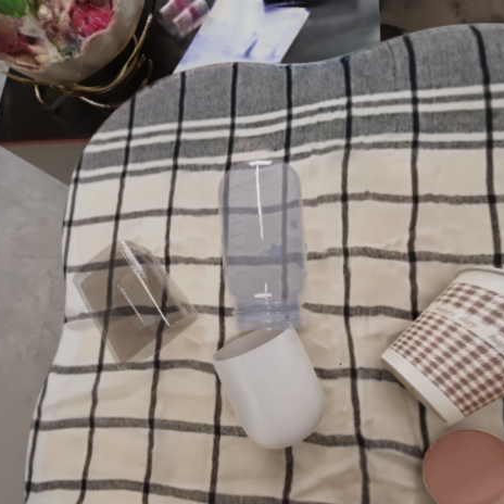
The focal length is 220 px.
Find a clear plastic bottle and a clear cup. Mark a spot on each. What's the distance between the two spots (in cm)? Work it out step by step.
Clear plastic bottle: at (262, 264), depth ≈ 15.0 cm
Clear cup: at (112, 287), depth ≈ 17.0 cm
Difference in the image plane ≈ 11.3 cm
Depth difference = 17.0 - 15.0 = 2.0 cm
Total distance = sqrt(difference in the image plane^2 + depth difference^2) = sqrt(11.3^2 + 2.0^2) = 11.5 cm
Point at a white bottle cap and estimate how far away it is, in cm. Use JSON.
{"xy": [287, 406], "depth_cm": 13.5}
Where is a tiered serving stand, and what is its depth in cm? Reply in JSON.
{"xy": [96, 27], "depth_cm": 31.2}
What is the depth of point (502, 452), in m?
0.137
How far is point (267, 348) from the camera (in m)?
0.141
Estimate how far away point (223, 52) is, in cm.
36.9
